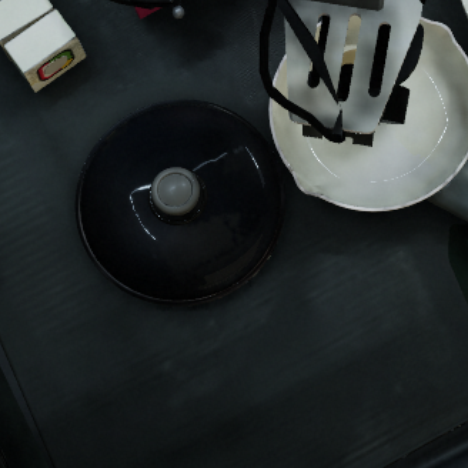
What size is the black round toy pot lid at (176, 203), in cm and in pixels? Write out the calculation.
Real size ≈ 11.8 cm
Edges: (74, 203), (285, 203)
Size in pixels = 285 - 74 = 211 px
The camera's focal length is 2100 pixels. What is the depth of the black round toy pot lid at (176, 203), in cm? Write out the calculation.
Distance = focal length × real size / size in pixels = 2100 × 11.8 / 211 = 117.4 cm
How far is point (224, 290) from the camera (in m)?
1.162
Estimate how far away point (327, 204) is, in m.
1.175
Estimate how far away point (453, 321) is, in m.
1.154
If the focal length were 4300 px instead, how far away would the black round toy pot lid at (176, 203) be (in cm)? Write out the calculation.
Distance = focal length × real size / size in pixels = 4300 × 11.8 / 211 = 240.5 cm
